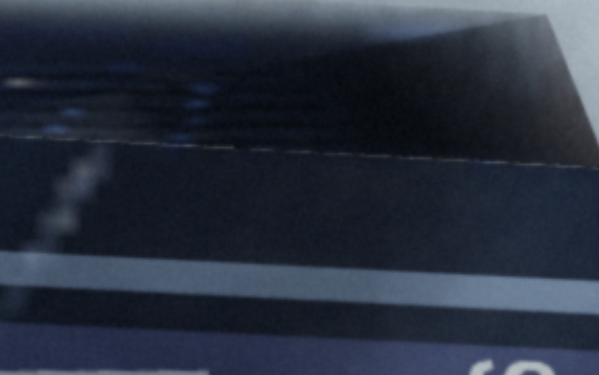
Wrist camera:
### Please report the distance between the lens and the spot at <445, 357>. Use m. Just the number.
0.127

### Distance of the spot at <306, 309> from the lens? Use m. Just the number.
0.127

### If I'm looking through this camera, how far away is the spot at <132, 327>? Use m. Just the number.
0.125

